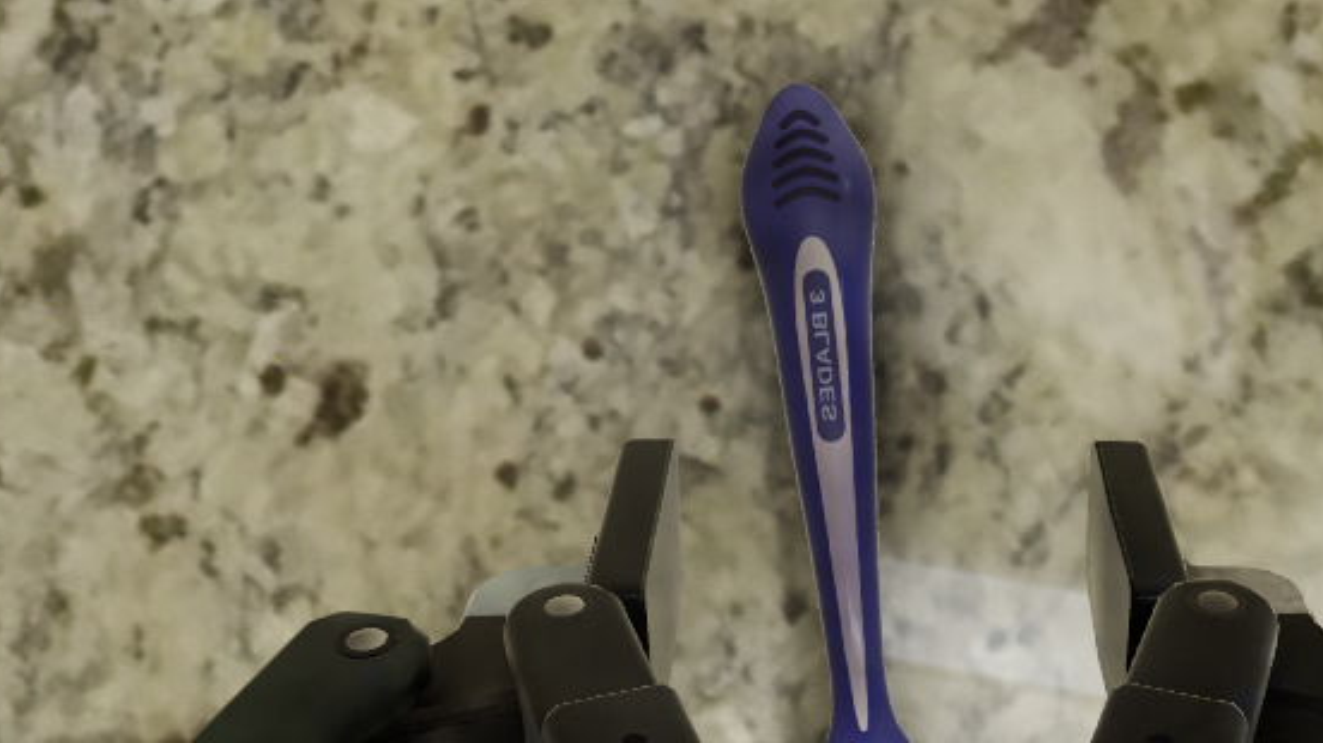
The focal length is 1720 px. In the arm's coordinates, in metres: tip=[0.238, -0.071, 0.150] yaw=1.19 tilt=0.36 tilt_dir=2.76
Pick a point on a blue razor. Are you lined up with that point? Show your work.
Blue razor: at (823, 197)
Where the gripper would land: (876, 454)
Gap right in the image ≈ -0.008 m
Gap up in the image ≈ 0.040 m
Image right, in the arm's axes = (cos(yaw), sin(yaw)) = (cos(1.19), sin(1.19)) = (0.372, 0.928)
Image up, in the arm's axes = (-sin(yaw), cos(yaw)) = (-0.928, 0.372)
Move = gap right × image right + gap up × image up = -0.008 × (0.372, 0.928) + 0.040 × (-0.928, 0.372) = (-0.040, 0.007) m
Goal = tip + move = (0.238, -0.071) + (-0.040, 0.007) = (0.198, -0.064) m
Length of the move = √((-0.040)² + 0.007²) = 0.041 m
Lined up (within 0.02 m)? 0.041 ≥ 0.02, so no
